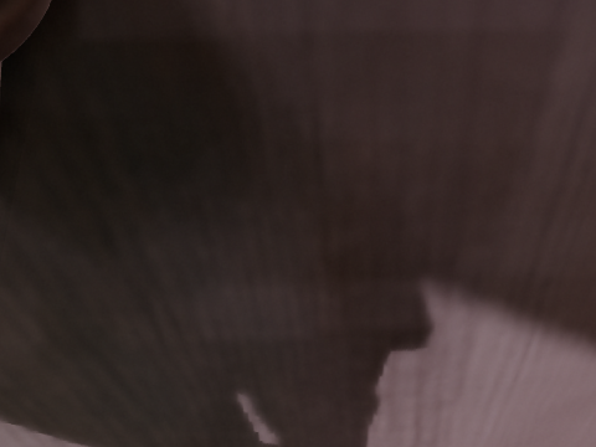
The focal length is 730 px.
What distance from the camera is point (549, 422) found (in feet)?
0.450

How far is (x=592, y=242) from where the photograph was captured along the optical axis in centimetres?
10.0

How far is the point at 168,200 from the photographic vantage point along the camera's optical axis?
94 mm

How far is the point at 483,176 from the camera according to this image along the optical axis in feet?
0.299

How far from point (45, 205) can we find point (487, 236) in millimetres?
58

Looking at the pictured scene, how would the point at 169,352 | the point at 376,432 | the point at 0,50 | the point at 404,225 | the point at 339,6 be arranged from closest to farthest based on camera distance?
the point at 0,50 → the point at 339,6 → the point at 404,225 → the point at 169,352 → the point at 376,432

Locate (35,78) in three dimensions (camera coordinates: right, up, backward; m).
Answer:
(-0.028, 0.016, -0.081)

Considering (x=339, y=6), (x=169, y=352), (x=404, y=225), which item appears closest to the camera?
(x=339, y=6)

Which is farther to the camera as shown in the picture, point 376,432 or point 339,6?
point 376,432

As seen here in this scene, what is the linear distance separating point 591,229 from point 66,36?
0.070 meters

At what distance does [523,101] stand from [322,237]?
0.032 m

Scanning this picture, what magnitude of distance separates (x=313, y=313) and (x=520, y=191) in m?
0.037

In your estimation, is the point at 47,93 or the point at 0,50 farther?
the point at 47,93

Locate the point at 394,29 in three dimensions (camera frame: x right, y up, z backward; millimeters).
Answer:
(10, 20, -76)

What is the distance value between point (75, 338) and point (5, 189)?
0.032 meters

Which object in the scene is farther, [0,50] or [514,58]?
[514,58]

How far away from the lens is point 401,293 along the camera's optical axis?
0.355 ft

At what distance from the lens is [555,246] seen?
0.330ft

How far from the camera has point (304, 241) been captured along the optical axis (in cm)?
10.0

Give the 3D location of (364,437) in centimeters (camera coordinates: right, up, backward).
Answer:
(1.3, -4.2, -14.1)

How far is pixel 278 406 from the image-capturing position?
0.132m

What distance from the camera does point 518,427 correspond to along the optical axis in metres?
0.138

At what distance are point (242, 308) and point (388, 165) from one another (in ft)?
0.115
